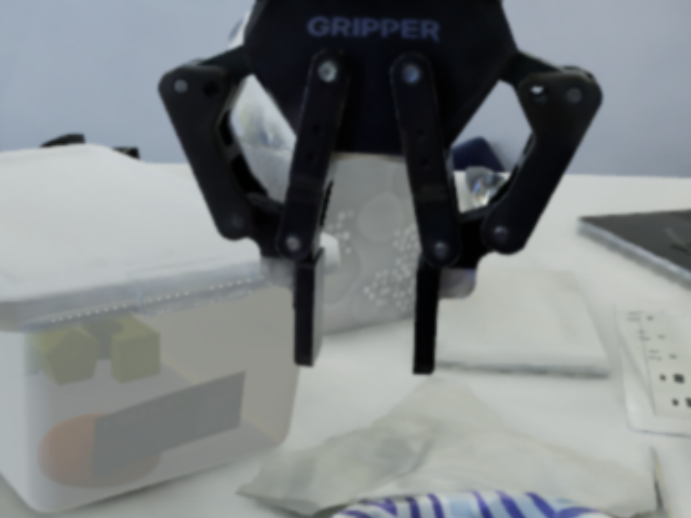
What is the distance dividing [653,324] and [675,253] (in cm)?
15.3

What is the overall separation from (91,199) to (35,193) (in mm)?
40

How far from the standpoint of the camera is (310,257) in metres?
0.360

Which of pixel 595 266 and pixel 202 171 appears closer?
pixel 202 171

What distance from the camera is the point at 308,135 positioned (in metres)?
0.339

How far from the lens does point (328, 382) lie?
711 mm

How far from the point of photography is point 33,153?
2.542 ft

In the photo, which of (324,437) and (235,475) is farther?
(324,437)

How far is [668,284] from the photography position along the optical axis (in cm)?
93.2

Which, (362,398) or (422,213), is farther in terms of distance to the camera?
(362,398)

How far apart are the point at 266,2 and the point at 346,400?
1.276ft

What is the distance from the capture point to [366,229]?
0.785 meters

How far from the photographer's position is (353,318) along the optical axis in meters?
0.798

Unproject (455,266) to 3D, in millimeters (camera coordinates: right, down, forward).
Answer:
(35, 2, 356)

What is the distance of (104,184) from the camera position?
696mm

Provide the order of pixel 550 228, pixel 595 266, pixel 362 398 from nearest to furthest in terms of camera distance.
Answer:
pixel 362 398
pixel 595 266
pixel 550 228

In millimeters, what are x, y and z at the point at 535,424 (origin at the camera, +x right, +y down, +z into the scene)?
(112, 99, 665)

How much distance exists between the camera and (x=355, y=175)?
2.517ft

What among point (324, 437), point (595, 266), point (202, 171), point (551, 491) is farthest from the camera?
point (595, 266)

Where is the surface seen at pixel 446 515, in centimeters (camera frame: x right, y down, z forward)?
(4.5, 11.7, 50.1)

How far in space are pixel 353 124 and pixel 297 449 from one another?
1.035ft

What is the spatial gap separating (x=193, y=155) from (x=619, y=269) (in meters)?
0.680

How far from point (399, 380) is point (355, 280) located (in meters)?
0.100
